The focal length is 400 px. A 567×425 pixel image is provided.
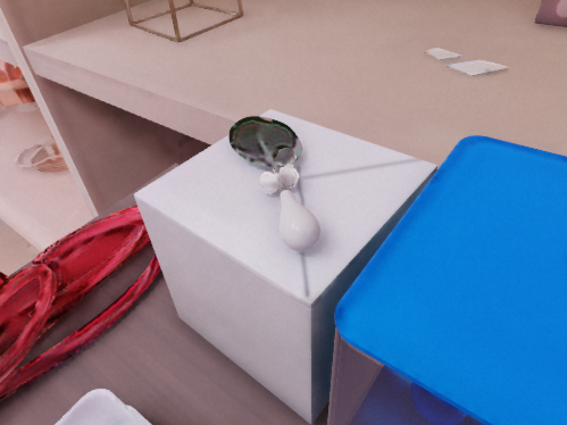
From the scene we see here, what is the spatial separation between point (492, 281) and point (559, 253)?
0.025m

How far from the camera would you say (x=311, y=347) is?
15.2 cm

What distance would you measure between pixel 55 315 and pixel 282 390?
15.4 centimetres

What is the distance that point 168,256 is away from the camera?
0.197m

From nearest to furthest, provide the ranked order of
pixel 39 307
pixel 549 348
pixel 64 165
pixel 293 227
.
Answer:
pixel 549 348, pixel 293 227, pixel 39 307, pixel 64 165

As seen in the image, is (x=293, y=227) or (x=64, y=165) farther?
(x=64, y=165)

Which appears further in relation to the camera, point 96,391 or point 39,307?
point 39,307

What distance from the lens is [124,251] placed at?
26.2 cm

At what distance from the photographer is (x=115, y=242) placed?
28.0cm

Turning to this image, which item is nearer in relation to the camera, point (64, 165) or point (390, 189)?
point (390, 189)

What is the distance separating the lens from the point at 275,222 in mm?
164

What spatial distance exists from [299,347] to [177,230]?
7.1 centimetres

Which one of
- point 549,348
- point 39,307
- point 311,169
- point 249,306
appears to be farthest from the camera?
point 39,307

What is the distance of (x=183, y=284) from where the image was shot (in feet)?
0.676

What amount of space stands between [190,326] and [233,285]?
0.092 metres

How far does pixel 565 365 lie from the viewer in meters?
0.100

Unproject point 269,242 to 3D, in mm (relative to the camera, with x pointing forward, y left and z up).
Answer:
(156, 6, -12)

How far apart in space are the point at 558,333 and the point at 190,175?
0.497 ft

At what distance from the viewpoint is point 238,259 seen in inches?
5.92

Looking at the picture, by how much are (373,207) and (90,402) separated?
14.9cm

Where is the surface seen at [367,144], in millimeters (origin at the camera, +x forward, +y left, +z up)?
(203, -42, 34)

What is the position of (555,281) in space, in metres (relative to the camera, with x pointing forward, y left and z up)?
(0.119, -0.078, -0.020)

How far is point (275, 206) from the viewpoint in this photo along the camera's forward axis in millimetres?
172
